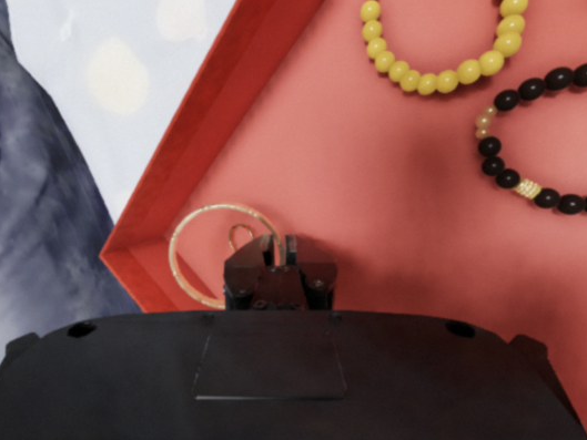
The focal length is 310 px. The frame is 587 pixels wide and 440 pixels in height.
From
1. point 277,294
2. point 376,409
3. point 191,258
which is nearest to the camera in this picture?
point 376,409

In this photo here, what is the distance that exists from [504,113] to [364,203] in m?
0.067

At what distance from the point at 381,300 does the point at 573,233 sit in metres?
0.084

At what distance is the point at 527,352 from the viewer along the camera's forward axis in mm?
77

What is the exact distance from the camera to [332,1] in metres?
0.144

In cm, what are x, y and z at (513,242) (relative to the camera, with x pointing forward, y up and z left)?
(13.9, -1.0, -9.4)

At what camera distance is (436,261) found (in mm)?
152

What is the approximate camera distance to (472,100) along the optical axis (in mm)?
133

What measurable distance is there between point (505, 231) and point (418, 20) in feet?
0.317

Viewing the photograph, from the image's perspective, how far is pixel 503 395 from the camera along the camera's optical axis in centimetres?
4.0

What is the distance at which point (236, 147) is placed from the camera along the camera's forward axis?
0.179 m

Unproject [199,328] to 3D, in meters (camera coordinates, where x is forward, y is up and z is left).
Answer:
(0.051, -0.018, 0.016)

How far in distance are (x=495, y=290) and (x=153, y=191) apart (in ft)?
0.568

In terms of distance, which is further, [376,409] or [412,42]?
[412,42]

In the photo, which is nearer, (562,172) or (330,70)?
(562,172)

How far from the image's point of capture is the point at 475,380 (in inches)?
1.68

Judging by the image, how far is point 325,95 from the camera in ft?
0.506
